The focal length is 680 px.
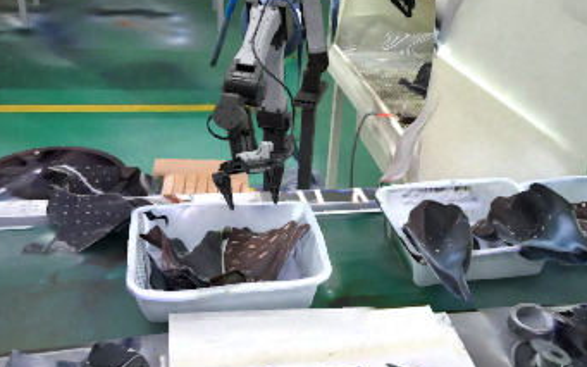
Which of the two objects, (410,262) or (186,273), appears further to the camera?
(410,262)

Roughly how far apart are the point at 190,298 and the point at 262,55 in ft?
1.751

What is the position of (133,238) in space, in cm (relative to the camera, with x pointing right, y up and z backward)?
(-32.5, -11.3, -140.4)

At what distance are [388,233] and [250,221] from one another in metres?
0.342

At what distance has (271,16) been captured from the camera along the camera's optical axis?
1.515m

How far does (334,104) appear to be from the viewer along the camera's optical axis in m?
2.736

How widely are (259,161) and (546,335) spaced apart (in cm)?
66.9

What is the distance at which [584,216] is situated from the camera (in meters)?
1.710

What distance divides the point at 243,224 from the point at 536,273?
0.687 m

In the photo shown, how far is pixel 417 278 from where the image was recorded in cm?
147.0

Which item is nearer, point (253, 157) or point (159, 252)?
point (253, 157)

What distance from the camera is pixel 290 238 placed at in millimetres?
1443

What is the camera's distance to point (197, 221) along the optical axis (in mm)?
1537

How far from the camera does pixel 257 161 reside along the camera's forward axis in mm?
1347

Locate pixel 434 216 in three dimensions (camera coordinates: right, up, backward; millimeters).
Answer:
(313, -72, -1489)

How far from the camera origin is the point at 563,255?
4.636ft

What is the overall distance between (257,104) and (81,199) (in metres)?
0.535

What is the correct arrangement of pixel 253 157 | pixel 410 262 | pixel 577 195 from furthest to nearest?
pixel 577 195 → pixel 410 262 → pixel 253 157

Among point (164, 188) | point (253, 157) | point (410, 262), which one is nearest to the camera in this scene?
point (253, 157)

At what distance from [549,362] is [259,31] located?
89.7 cm

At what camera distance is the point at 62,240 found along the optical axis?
156.9 centimetres

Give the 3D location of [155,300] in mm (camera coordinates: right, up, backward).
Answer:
(-259, -221, -1292)

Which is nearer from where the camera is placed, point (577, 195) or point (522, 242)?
point (522, 242)
